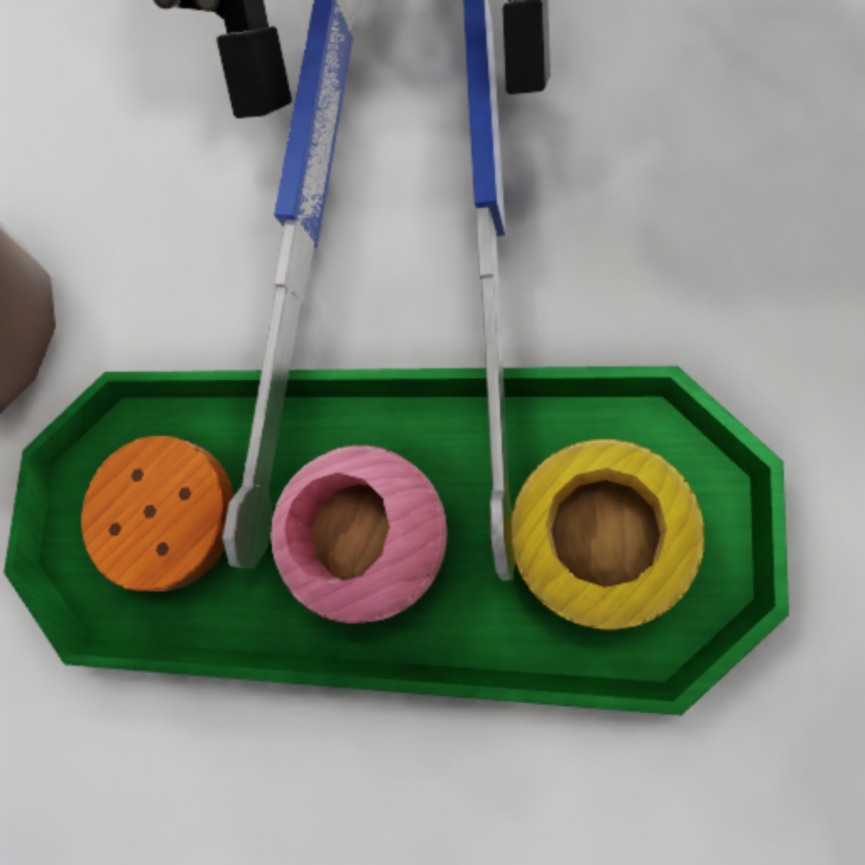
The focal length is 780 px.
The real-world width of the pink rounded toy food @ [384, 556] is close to 0.03 m.
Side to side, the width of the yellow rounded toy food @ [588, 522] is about 0.04 m.
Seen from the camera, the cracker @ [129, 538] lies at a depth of 0.18 m.
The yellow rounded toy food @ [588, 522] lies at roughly 0.15 m from the camera.
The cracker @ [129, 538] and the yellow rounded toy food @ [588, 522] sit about 0.10 m from each other.
